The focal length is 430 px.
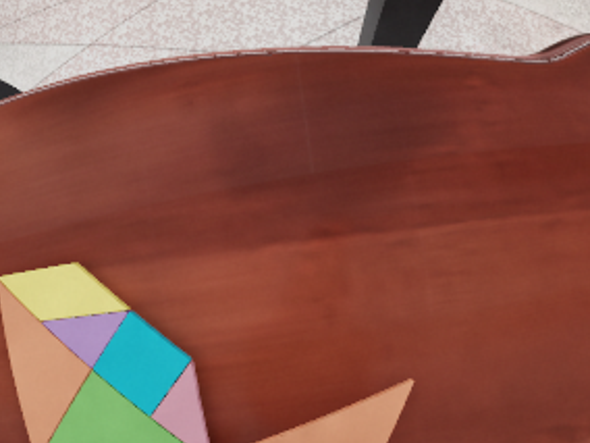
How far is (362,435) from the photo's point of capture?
14.7 cm

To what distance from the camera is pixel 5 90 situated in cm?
43.6

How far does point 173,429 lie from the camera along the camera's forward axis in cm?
19.0

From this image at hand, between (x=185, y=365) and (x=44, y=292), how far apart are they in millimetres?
85

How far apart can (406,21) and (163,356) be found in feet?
0.967

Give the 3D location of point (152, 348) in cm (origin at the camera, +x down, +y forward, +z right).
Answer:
(6.0, 19.4, -6.9)

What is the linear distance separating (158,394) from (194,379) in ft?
0.067

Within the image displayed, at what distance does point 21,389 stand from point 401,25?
366 millimetres

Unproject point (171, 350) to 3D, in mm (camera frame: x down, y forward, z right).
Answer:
(60, 194, -59)

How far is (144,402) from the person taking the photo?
0.192 metres

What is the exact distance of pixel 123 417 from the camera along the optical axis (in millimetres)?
191

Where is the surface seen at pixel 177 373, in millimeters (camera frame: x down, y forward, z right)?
(71, 193, -56)

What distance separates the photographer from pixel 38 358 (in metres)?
0.194

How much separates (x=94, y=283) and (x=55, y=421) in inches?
3.23

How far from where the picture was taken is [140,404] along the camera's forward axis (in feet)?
0.629

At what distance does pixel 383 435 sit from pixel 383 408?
1.1 cm

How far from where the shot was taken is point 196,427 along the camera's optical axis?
19.0 cm

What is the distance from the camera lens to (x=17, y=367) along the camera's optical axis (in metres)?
0.194
